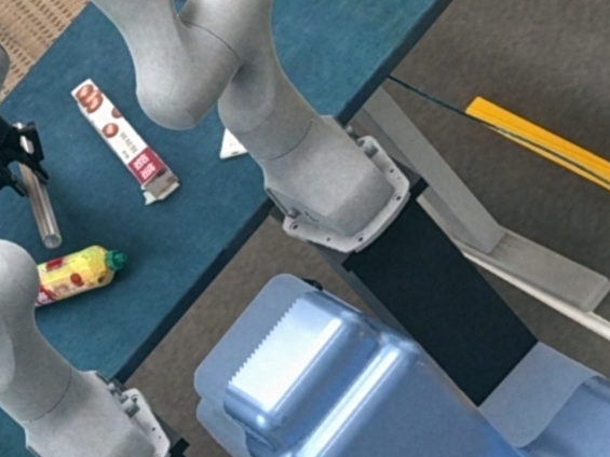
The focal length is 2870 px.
[request] Which is more close to camera, the point at <62, 114> or the point at <204, 101>? Tell me briefly.
[reply] Should be the point at <204, 101>.
[request] From where this photo was taken, how far away is the long white box near <84, 95> in m? A rough figure will do. Answer in a sentence.
[reply] The depth is 4.6m.
[request] Estimate how far from the lens the yellow bottle near <59, 281> is. Answer in m. A rough figure will do. Answer in a sentence.
[reply] The depth is 4.3m.
